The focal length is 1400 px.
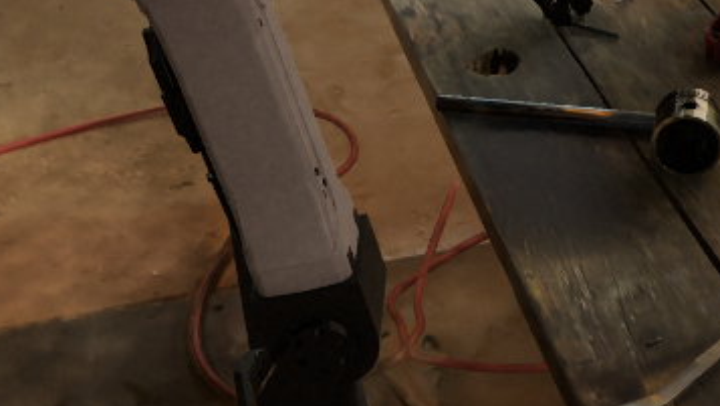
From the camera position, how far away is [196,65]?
68.7cm

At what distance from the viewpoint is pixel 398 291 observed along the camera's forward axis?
232.7 cm

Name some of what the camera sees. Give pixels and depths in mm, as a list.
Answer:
- red cable (416, 336): 2226 mm
- wrench (702, 366): 885 mm
- metal piston (678, 136): 1109 mm
- long steel bar (446, 106): 1189 mm

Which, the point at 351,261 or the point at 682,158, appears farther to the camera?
the point at 682,158

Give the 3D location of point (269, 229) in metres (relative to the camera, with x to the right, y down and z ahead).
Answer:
(-0.047, 0.014, 0.733)

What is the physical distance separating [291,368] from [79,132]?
2.177m

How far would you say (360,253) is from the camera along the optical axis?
760mm

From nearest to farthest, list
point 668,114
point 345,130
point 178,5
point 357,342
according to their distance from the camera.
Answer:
point 178,5, point 357,342, point 668,114, point 345,130

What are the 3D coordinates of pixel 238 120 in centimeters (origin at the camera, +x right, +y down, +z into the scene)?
(-6.0, -4.1, 70.1)

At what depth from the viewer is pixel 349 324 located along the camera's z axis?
0.754 m

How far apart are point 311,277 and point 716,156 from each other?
449mm

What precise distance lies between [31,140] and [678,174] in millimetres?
1969

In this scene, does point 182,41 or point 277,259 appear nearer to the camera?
point 182,41

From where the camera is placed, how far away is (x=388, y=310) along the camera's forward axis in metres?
2.290

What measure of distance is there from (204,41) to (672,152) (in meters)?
0.536

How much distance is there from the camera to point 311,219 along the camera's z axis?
72.8 cm

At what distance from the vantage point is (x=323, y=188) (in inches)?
28.76

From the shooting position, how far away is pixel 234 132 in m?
0.705
